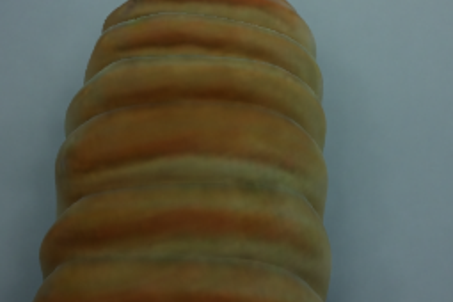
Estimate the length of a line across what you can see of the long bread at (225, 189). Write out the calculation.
Actual span ≈ 6.2 cm
Opposite edges: (55, 189), (328, 189)
Span in pixels = 328 − 55 = 273 px
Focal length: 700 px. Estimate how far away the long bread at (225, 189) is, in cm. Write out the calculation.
Distance = focal length × actual span ÷ span in pixels = 700 × 6.2 ÷ 273 = 15.9 cm
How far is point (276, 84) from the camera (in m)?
0.164
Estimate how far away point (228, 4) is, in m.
0.179
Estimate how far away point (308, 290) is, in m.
0.140
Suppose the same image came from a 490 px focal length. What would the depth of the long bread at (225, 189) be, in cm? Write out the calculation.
Distance = focal length × actual span ÷ span in pixels = 490 × 6.2 ÷ 273 = 11.1 cm
